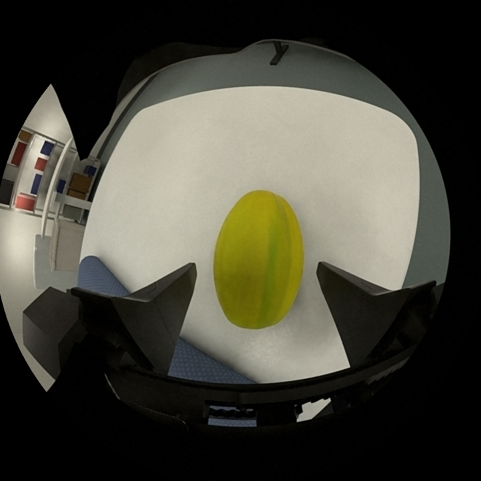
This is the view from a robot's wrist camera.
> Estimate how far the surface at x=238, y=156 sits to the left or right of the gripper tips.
16 millimetres left or so.
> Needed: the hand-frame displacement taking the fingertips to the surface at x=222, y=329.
Approximately 31 millimetres left, 86 millimetres down and 16 millimetres forward.
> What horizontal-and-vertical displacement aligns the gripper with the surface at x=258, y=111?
About 9 millimetres right and 153 millimetres up.
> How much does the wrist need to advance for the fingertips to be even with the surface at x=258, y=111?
About 131 millimetres.
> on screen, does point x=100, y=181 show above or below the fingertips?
Point x=100, y=181 appears above the fingertips in the picture.
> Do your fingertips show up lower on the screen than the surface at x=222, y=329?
No.
